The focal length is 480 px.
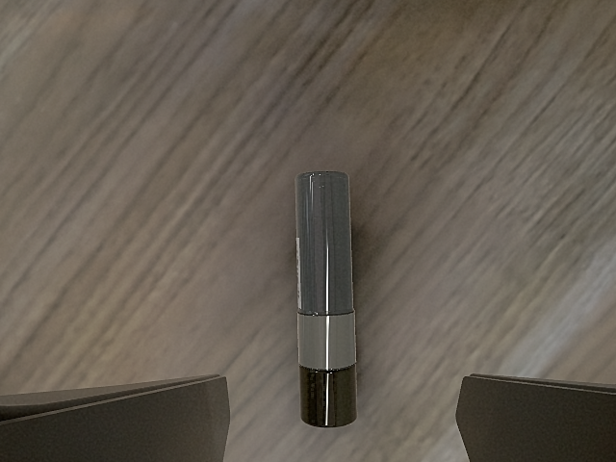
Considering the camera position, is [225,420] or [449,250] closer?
[225,420]

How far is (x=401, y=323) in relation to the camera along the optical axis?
6.21 inches

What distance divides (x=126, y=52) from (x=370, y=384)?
0.450 feet

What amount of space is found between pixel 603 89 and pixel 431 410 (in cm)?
12.2

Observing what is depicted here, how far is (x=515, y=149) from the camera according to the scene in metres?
0.159

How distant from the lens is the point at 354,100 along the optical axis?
0.159m

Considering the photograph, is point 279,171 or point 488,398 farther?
point 279,171

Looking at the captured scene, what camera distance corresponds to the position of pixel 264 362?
157 mm

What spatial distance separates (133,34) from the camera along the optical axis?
6.29 inches

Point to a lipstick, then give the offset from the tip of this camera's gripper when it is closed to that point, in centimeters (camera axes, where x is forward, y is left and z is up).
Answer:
(337, 403), offset (4.5, -0.2, -1.8)

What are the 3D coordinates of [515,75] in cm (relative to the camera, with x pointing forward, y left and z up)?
(16.0, -7.0, 5.2)

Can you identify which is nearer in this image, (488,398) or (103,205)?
(488,398)

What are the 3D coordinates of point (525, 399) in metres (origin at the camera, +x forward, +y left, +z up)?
(0.066, -0.030, -0.023)

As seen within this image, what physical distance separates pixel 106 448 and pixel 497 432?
2.36 inches

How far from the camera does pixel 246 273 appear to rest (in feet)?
0.519

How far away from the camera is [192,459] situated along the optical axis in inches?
2.65

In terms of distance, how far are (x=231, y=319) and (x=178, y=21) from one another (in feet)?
0.332

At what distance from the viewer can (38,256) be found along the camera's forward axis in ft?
0.518
